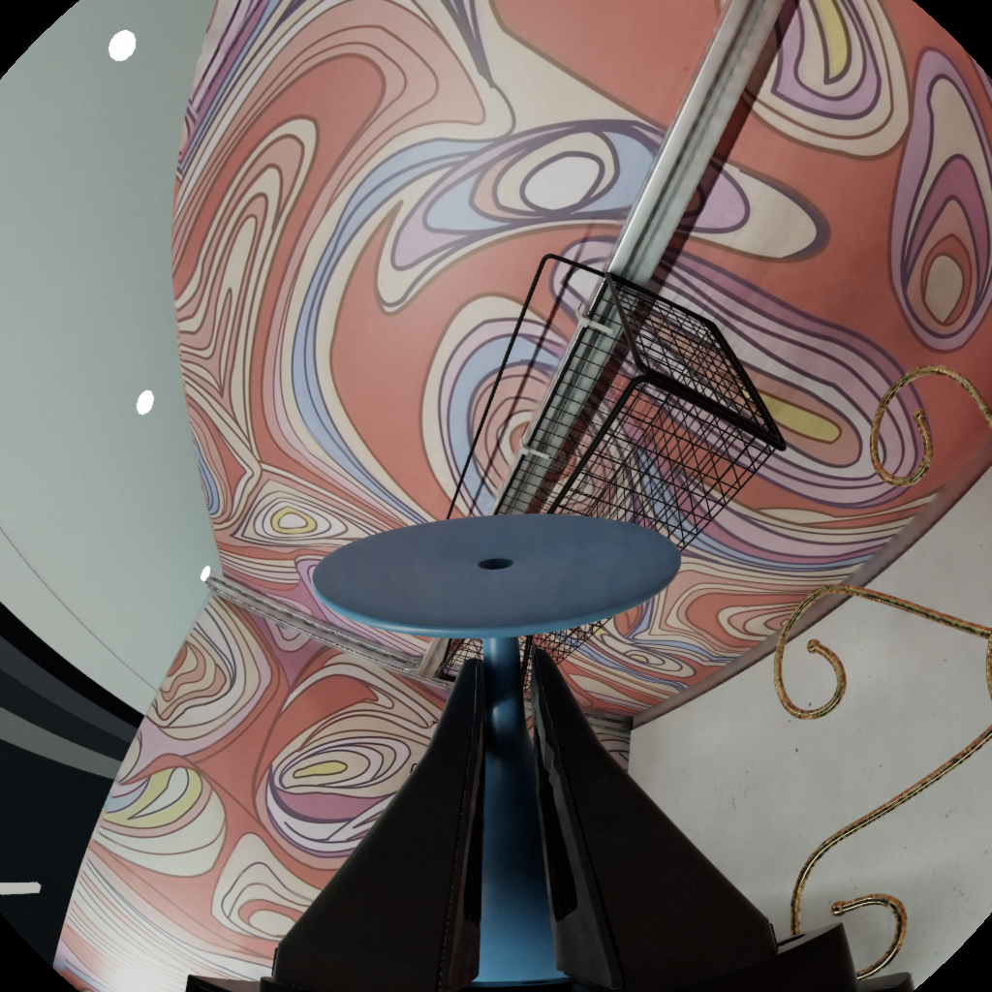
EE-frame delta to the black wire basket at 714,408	91 millimetres right / 33 millimetres up / 97 millimetres forward.
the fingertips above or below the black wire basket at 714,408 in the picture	Below.
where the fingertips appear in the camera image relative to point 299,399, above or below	Below.
